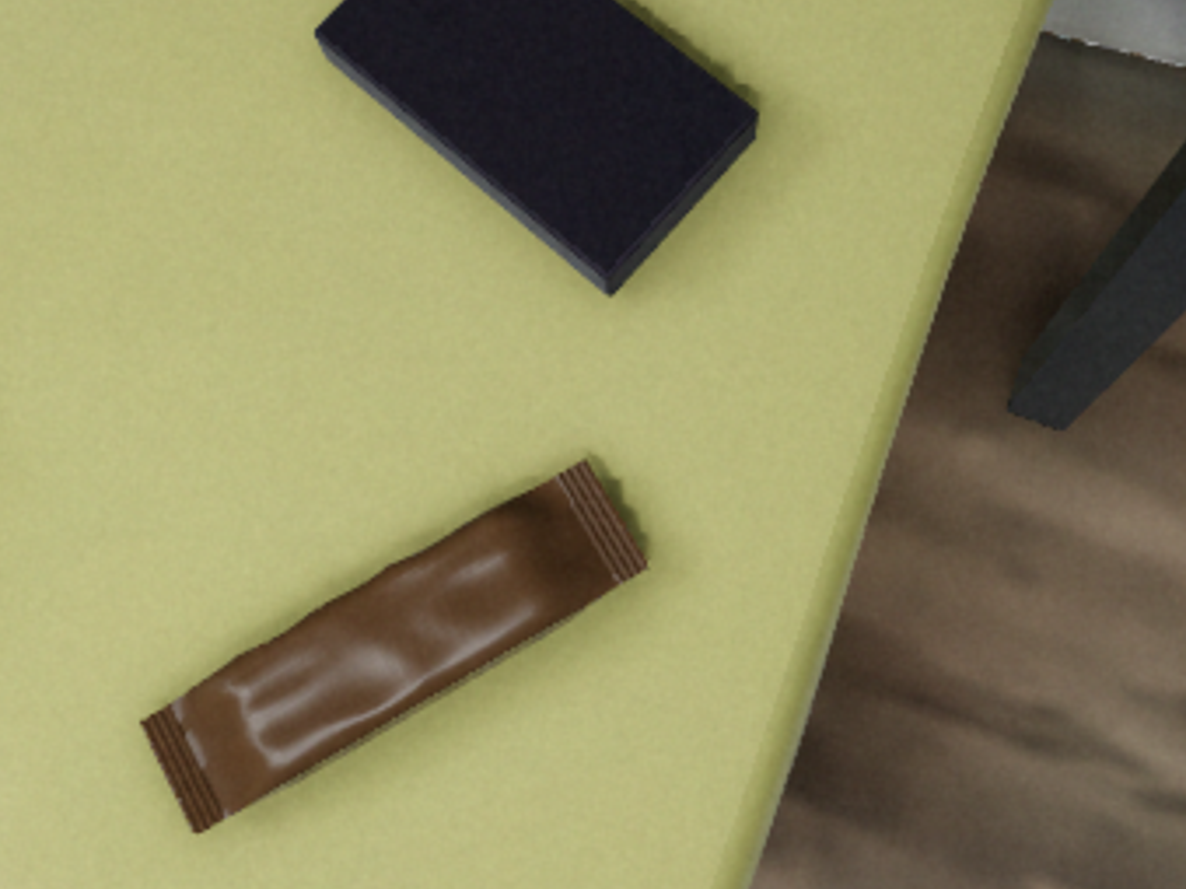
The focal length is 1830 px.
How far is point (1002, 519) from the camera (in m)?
1.313
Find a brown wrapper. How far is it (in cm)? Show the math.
Location: (439, 635)
Endpoints: (164, 780), (618, 511)
Span in the image = sqrt((618 - 164)^2 + (780 - 511)^2) = 528 px
True span ≈ 17.1 cm
Depth = focal length * true span / span in the image = 1830 * 17.1 / 528 = 59.3 cm
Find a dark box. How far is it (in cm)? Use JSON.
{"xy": [547, 138], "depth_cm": 62.4}
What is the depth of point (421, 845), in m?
0.589
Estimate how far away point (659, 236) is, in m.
0.623
